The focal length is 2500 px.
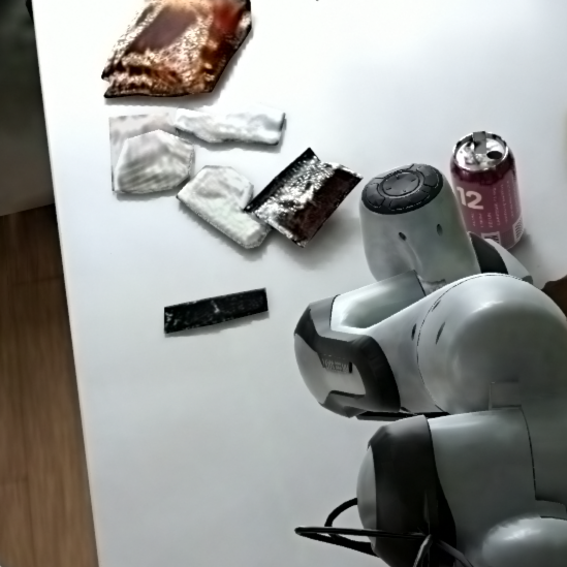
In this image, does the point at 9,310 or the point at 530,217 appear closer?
the point at 530,217

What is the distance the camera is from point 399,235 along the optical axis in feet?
6.71

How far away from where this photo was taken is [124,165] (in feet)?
9.01

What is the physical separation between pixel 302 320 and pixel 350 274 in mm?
557

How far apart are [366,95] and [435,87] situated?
7.7cm

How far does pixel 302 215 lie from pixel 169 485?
0.35 meters

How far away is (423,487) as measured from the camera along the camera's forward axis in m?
1.63

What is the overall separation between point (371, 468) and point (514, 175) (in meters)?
0.91

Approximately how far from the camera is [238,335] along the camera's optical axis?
256.2 cm

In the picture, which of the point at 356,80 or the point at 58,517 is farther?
the point at 58,517

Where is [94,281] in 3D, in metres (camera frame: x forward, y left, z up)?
(2.646, 0.200, 0.002)

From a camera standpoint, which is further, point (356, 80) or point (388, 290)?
point (356, 80)

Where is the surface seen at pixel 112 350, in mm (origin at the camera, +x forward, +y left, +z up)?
(2575, 176, -69)

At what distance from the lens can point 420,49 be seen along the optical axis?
2807 mm

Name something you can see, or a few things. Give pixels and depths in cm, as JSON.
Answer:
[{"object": "white sachet", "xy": [255, 122], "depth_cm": 276.2}, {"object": "orange-brown bag", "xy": [191, 60], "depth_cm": 282.7}, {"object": "dark small packet", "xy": [304, 197], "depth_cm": 263.8}]

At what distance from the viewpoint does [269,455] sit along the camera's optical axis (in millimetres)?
2449

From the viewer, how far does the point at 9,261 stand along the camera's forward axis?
373.1 cm

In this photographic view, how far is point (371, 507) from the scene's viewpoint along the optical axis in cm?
165.1
